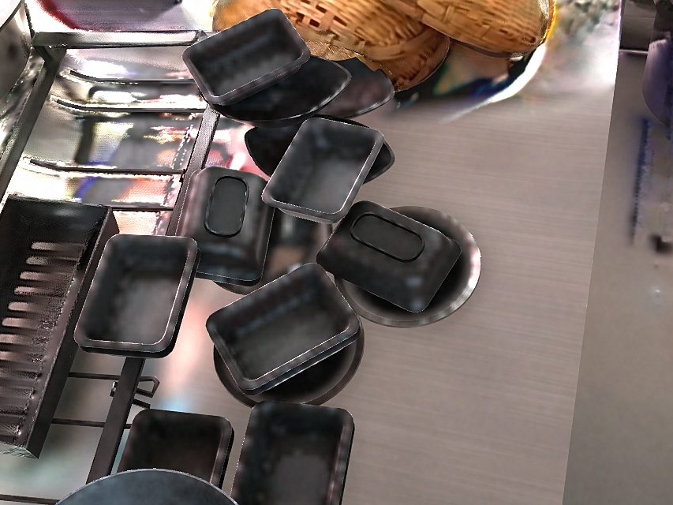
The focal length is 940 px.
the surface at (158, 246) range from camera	66.5 cm
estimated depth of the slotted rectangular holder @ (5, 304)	71.8 cm
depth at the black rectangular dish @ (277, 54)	77.7 cm
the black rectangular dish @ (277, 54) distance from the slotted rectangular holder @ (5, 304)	29.6 cm
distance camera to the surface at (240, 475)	58.7 cm
